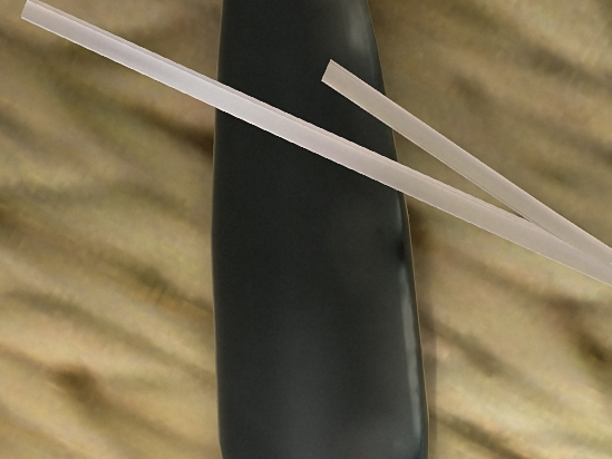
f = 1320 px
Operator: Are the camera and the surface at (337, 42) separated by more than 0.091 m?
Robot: Yes.
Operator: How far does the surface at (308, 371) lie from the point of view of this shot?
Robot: 0.166 m.
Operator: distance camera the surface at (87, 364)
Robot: 0.189 m.
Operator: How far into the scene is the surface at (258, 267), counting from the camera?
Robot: 0.165 m.
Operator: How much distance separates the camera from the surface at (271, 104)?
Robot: 0.161 m.
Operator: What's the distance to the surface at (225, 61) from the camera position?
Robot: 0.164 m.
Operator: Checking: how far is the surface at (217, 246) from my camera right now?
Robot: 0.168 m.
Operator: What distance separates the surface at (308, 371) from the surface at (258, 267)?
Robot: 0.015 m.
